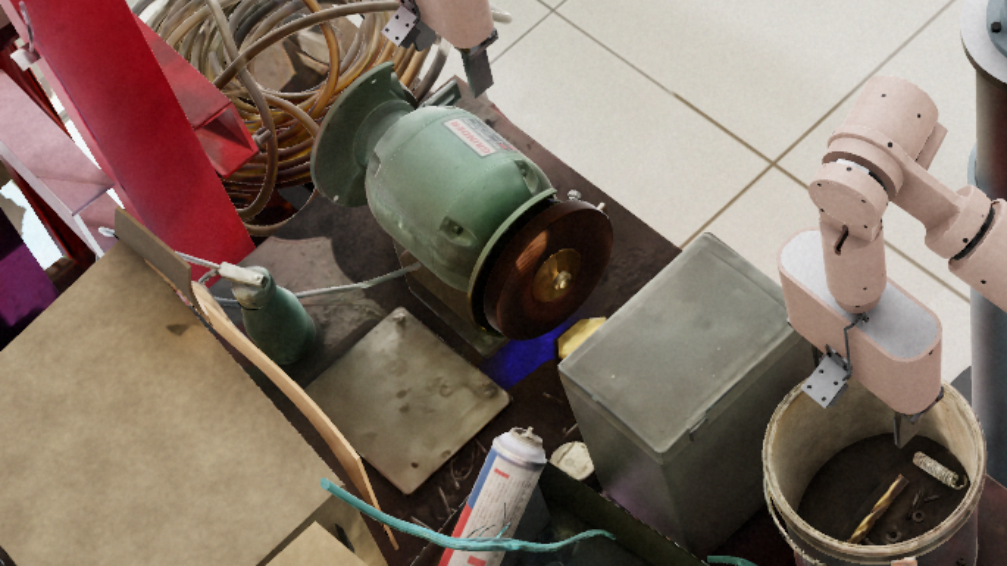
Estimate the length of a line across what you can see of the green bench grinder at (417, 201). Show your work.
Physical span ≈ 33.3 cm
Edges: (310, 167), (608, 262)
Span in pixels = sqrt((608 - 310)^2 + (262 - 167)^2) = 313 px
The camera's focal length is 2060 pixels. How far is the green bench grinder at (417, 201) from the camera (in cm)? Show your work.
Depth = focal length * physical span / span in pixels = 2060 * 33.3 / 313 = 219.2 cm
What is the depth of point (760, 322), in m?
1.865
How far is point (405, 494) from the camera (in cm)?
208.9
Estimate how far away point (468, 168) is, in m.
2.070
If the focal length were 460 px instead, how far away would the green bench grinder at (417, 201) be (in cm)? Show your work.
Depth = focal length * physical span / span in pixels = 460 * 33.3 / 313 = 48.9 cm
